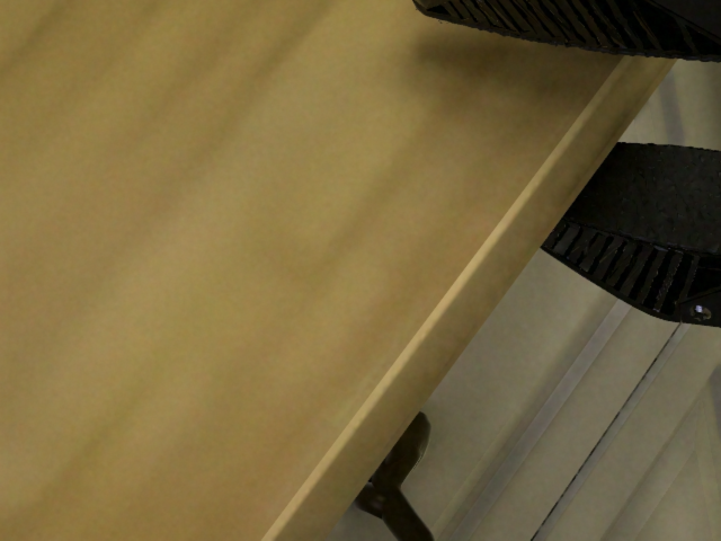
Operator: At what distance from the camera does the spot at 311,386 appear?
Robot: 480 mm.
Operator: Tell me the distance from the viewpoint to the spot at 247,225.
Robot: 509 mm.
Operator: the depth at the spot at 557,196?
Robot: 510 mm.
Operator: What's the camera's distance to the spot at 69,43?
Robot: 553 mm.
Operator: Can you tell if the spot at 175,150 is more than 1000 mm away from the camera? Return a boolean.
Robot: False
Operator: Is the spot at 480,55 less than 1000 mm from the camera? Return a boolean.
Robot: True
